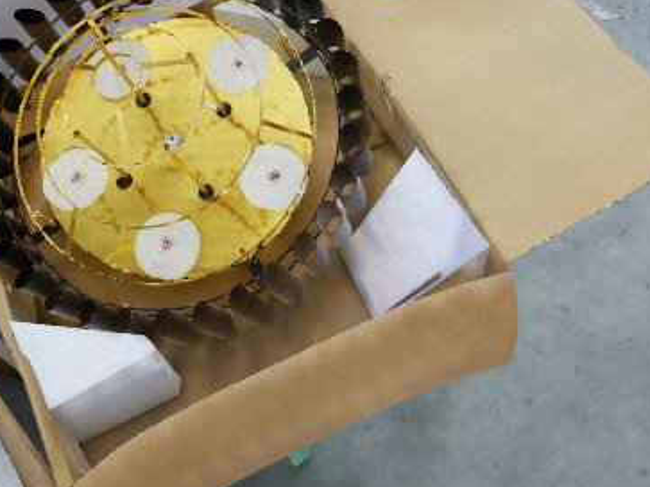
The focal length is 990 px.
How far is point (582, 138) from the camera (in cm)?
111.9
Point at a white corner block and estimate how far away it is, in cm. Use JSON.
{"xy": [76, 360], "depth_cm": 108.1}
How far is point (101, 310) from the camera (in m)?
1.12
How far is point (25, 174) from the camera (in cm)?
138.9
